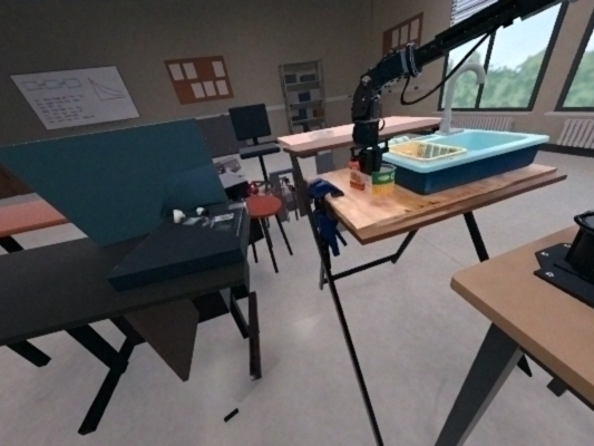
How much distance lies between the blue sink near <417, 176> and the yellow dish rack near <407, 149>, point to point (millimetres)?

162 mm.

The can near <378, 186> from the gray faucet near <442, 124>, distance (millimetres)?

414 mm.

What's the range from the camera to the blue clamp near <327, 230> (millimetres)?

609 mm.

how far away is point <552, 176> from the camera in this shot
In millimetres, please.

484 mm.

